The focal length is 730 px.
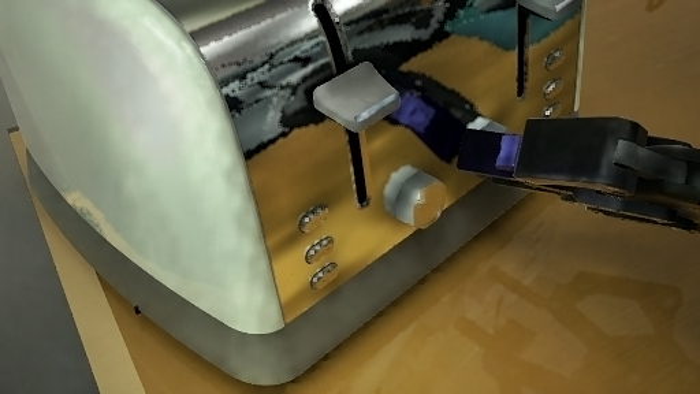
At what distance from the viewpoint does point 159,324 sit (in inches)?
14.80

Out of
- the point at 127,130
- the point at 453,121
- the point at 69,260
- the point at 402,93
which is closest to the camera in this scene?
the point at 127,130

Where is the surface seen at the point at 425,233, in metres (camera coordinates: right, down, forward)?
(0.040, 0.019, 0.386)

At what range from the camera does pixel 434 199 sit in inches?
14.20

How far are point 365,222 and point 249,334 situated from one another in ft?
0.25

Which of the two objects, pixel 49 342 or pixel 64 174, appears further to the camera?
pixel 49 342

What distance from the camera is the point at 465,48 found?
35.0cm

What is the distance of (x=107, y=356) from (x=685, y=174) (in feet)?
0.93

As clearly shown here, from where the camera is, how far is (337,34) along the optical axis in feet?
1.01

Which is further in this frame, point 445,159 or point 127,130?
point 445,159

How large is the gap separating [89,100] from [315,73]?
0.11 m

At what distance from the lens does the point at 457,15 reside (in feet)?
1.11

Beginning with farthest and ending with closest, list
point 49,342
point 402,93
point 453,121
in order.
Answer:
1. point 49,342
2. point 453,121
3. point 402,93

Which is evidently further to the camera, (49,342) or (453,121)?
(49,342)

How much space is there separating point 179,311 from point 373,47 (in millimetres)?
160

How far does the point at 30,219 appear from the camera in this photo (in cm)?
62.8

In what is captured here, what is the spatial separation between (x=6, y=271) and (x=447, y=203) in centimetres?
44.1

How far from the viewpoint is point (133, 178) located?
1.061 feet

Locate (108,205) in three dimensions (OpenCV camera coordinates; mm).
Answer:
(-119, 4, 361)

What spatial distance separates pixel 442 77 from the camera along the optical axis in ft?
1.13

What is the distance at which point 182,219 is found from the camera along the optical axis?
31.2cm

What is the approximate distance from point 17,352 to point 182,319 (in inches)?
16.44

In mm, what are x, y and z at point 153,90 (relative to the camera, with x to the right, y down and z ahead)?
(-75, -40, 277)
